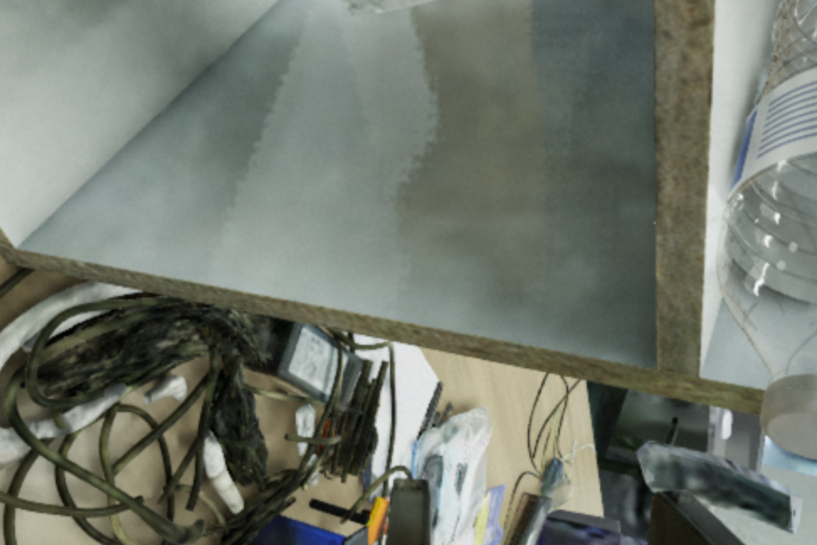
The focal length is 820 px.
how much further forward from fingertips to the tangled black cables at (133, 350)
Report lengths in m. Approx. 0.282 meters.
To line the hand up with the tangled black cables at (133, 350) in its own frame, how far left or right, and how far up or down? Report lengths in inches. Left 6.6 inches, down 1.4 inches.
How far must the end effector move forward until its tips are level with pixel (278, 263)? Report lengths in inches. Approx. 6.6 inches.
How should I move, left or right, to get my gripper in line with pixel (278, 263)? Left.
